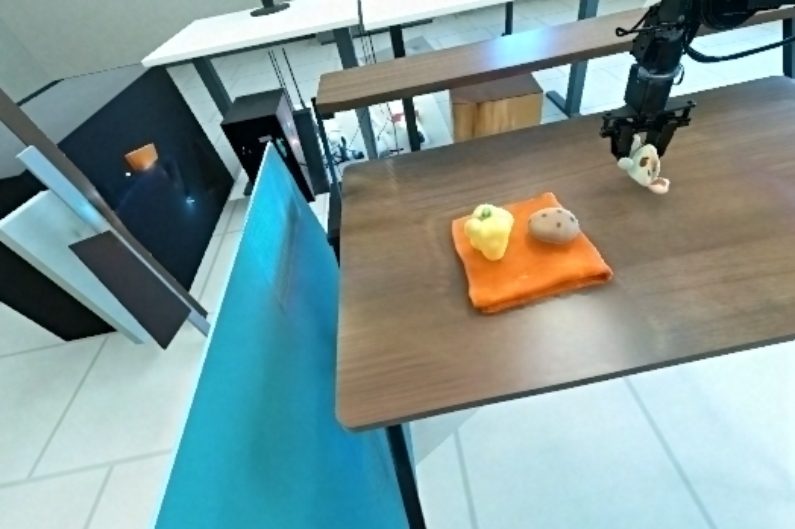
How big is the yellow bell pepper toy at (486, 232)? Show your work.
True size ≈ 4.9 cm
Endpoints: (480, 249), (496, 207)
Size in pixels = √((496 − 480)² + (249 − 207)²) = 45 px
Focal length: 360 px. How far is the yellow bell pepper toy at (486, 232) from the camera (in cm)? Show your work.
Depth = focal length × true size ÷ size in pixels = 360 × 4.9 ÷ 45 = 39.2 cm
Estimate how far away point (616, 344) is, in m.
0.331
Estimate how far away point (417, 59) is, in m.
0.581
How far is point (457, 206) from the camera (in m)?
0.505
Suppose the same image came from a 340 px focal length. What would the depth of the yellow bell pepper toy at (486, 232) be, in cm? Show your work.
Depth = focal length × true size ÷ size in pixels = 340 × 4.9 ÷ 45 = 37.0 cm
